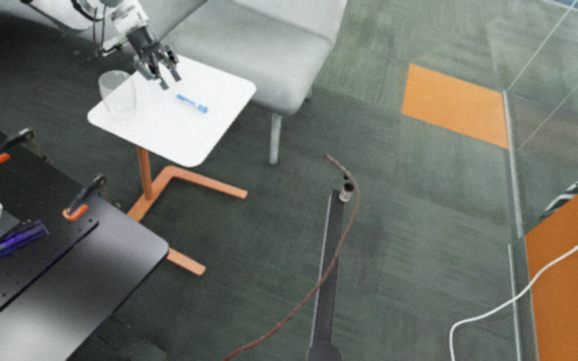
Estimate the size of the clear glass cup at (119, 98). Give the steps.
Physical span: about 12.5 cm
Endpoints: (113, 71), (124, 118)
Span in the image = sqrt((124 - 113)^2 + (118 - 71)^2) = 48 px
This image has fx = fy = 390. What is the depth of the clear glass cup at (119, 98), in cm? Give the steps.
Depth = focal length * physical span / span in the image = 390 * 12.5 / 48 = 101.6 cm
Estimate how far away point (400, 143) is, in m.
2.183
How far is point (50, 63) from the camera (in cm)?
208.7
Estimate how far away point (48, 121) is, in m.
1.844
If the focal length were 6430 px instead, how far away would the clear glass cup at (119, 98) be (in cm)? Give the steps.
Depth = focal length * physical span / span in the image = 6430 * 12.5 / 48 = 1674.5 cm
